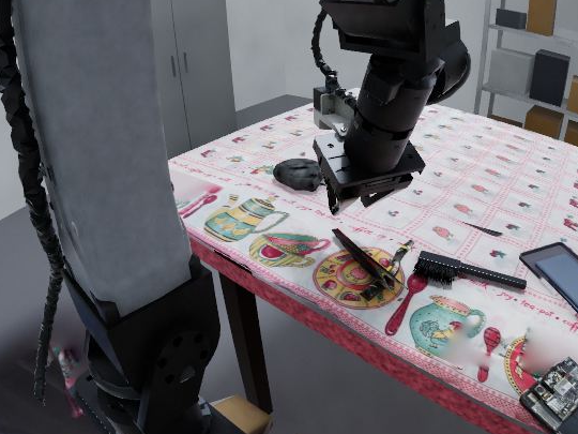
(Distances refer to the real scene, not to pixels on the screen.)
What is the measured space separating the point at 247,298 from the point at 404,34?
2.306ft

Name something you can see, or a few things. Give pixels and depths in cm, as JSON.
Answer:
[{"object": "rectangular phone component", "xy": [549, 269], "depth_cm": 42.2}, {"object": "black cleaning brush", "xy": [451, 268], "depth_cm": 42.9}, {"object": "circuit board", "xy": [576, 390], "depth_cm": 27.5}, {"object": "dark tweezers", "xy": [365, 259], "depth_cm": 44.9}]

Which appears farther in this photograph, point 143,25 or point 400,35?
point 400,35

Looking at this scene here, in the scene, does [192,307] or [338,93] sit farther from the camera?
[338,93]

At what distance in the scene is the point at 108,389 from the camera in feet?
0.687

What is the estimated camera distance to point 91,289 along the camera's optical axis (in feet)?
0.564

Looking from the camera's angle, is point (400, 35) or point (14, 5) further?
point (400, 35)

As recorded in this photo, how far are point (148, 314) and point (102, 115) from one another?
0.305 feet

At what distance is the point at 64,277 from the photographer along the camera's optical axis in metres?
0.203

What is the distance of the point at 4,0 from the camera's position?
0.371 feet

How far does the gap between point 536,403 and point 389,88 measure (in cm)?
28.6

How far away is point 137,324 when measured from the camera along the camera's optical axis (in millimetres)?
179

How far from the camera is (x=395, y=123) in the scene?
0.329 m

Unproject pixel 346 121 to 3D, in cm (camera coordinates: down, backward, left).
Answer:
(-9.9, -41.5, -5.8)

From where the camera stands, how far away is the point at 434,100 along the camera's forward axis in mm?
360

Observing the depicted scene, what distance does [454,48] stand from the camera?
13.47 inches

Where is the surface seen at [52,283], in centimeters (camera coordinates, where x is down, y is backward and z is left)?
(4.2, -25.2, 16.5)

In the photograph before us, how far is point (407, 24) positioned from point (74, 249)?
0.244 metres
